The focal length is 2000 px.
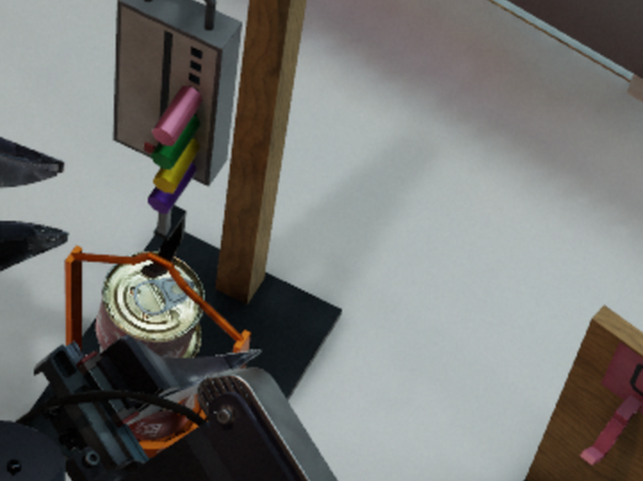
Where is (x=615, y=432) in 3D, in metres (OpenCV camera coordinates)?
(0.150, 0.098, 1.021)

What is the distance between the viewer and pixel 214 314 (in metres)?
1.031

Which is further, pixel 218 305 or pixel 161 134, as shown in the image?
pixel 218 305

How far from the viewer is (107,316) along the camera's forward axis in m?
1.041

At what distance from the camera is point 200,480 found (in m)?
0.782

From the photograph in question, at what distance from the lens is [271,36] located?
1.002 m

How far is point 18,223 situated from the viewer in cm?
95.9

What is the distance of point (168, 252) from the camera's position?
3.345ft

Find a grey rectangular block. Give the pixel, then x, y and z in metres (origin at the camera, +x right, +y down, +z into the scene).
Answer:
(168, 40), at (-0.066, -0.086, 0.861)

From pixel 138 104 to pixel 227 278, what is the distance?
296 millimetres

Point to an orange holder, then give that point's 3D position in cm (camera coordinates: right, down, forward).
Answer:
[243, 341], at (-4.1, 5.2, 103.7)

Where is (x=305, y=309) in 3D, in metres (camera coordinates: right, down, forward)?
(-0.010, 0.041, 1.205)

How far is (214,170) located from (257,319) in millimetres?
282

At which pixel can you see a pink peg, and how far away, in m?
(171, 120), 0.866 m

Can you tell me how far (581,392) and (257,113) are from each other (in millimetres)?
225

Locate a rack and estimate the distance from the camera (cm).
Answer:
[636,415], 103.2 cm

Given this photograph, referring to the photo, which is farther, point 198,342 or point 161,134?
point 198,342

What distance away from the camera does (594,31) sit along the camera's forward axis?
4.319 feet

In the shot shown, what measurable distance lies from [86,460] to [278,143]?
31.0 cm

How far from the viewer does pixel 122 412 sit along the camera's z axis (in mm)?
842

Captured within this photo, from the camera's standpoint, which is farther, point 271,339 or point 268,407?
point 271,339
